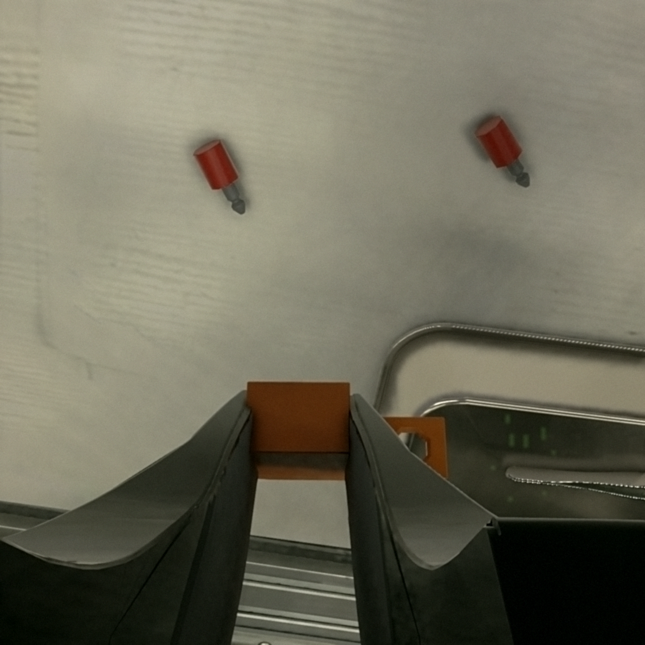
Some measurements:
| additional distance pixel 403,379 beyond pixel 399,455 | 22.4cm |
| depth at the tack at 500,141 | 28.0cm |
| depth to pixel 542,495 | 33.4cm |
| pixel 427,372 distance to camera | 32.3cm |
